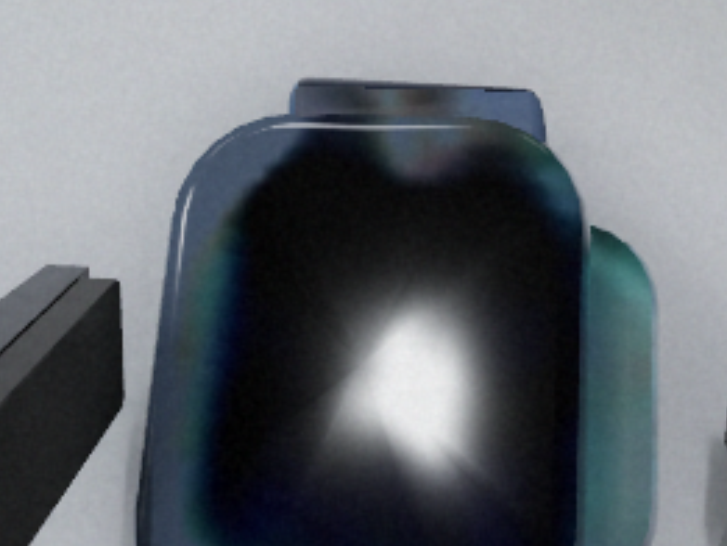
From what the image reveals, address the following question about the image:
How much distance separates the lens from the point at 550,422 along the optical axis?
0.311 ft

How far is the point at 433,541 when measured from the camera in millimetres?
93

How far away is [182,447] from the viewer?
9.8 centimetres

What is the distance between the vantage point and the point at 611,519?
97mm

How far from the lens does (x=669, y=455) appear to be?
0.389 feet

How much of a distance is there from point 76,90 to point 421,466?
0.204ft

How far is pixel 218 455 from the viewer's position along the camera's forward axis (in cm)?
9.7

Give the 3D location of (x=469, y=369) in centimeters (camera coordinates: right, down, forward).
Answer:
(0.9, 0.8, 9.7)

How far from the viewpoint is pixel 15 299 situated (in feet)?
0.294

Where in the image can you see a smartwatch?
[371, 257]

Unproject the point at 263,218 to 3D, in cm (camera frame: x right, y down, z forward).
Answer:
(-0.9, -0.5, 10.3)

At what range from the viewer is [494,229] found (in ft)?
0.329
